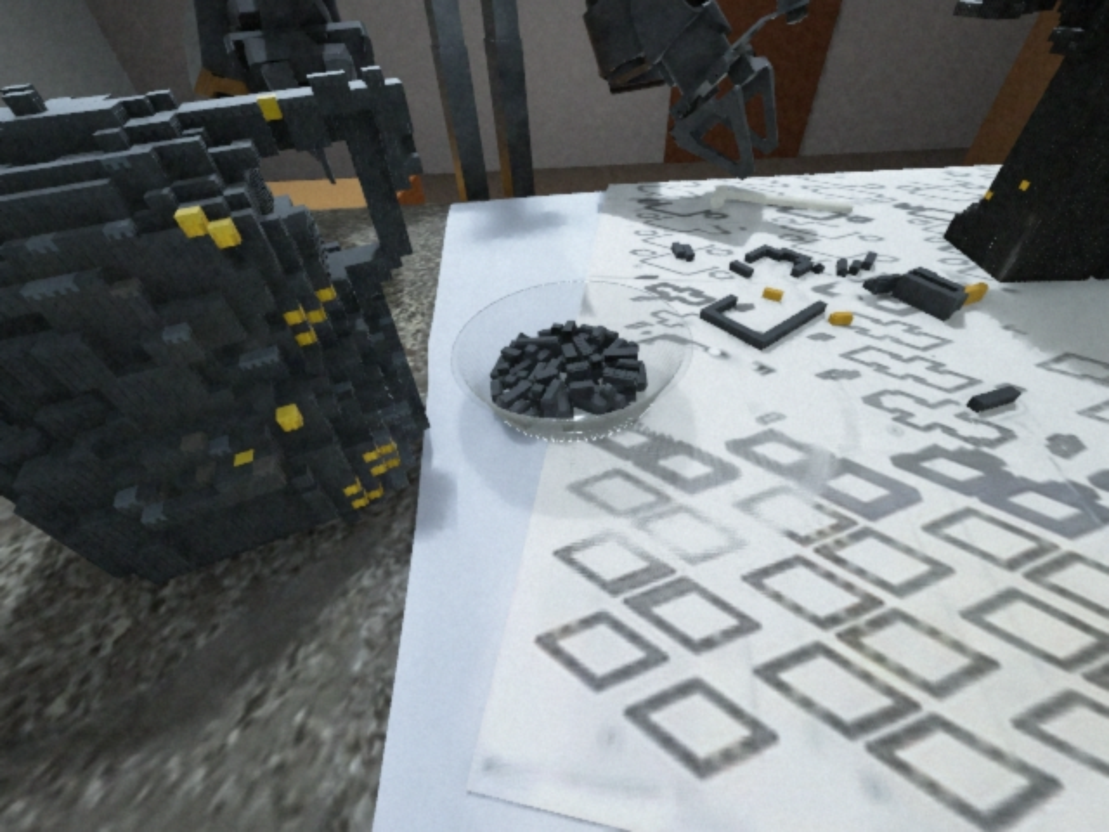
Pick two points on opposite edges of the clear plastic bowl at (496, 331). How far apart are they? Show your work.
Physical size ≈ 14.2 cm
Edges: (450, 361), (691, 361)
Size in pixels = 691 - 450 = 241 px
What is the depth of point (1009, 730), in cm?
16.4
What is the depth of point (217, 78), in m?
0.518
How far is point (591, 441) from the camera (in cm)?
27.8
